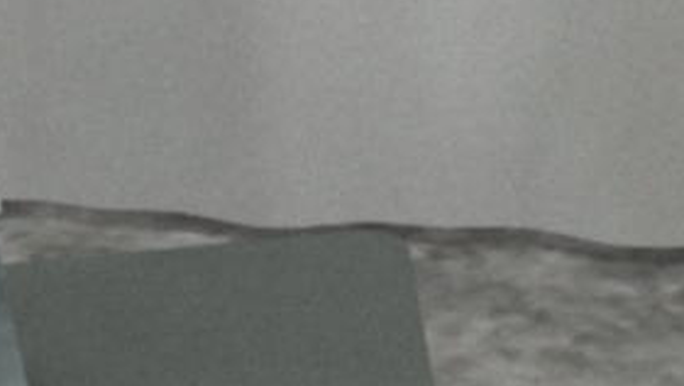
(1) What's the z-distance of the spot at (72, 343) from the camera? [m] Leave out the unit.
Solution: 4.62
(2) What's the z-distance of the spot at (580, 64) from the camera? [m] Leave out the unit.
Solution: 6.07
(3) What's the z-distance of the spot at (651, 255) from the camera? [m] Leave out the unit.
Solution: 6.22
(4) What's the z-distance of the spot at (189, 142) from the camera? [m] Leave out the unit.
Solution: 6.20
